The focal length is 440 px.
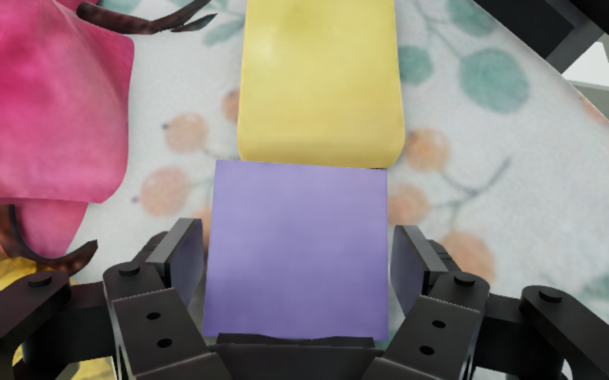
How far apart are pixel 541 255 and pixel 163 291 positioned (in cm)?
15.4

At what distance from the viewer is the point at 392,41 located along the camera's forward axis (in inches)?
6.99

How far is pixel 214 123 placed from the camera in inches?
7.62

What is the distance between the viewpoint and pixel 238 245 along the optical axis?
127mm

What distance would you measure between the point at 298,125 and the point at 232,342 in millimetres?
97

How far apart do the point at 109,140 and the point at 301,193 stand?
9.2 centimetres

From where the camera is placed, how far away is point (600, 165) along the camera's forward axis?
0.19 meters

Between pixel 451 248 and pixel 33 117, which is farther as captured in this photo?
pixel 451 248

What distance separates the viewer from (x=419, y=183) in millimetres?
187

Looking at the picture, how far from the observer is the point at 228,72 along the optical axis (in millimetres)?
201

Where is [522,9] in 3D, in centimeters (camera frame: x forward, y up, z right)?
(23.6, 9.6, 11.7)

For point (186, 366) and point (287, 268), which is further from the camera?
point (287, 268)

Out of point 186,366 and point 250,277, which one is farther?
point 250,277

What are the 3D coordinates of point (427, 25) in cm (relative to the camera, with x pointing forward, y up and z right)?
(21.2, 7.9, 5.9)

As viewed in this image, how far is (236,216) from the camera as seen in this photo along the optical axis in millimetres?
130

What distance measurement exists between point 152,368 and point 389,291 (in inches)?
4.73

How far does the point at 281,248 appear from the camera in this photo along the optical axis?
0.418ft
